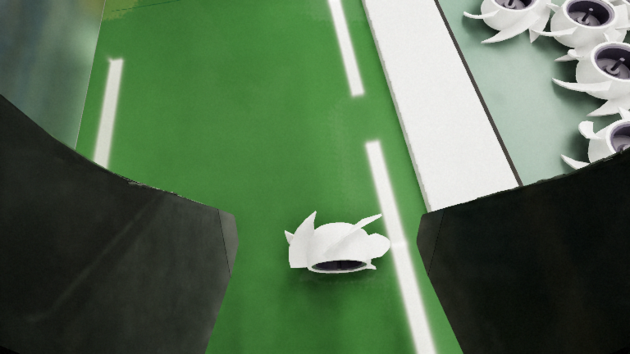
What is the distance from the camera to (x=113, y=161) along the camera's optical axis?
0.19 metres

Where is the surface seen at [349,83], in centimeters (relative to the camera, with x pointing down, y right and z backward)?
(-5.4, 1.9, -19.8)

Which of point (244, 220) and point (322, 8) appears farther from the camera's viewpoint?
point (322, 8)

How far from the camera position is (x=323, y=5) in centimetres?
22.9

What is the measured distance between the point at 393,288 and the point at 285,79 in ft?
0.42

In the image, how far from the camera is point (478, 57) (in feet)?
0.62

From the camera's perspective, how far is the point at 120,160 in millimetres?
187

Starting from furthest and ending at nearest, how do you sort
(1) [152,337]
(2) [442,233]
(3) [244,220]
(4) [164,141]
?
1. (4) [164,141]
2. (3) [244,220]
3. (2) [442,233]
4. (1) [152,337]

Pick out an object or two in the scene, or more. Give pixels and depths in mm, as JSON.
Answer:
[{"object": "white rotor", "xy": [613, 69], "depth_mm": 164}]

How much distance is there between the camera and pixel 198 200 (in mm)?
173

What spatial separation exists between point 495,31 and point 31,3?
321mm

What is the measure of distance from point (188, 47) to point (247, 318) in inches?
6.70

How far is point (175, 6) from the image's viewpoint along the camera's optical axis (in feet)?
0.79

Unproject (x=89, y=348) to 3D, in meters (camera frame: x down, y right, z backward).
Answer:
(0.021, -0.027, -0.042)

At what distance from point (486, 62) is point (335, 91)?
83 millimetres

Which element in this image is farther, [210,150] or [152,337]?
[210,150]

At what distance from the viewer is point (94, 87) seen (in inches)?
8.40

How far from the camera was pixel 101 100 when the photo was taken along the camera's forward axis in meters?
0.21
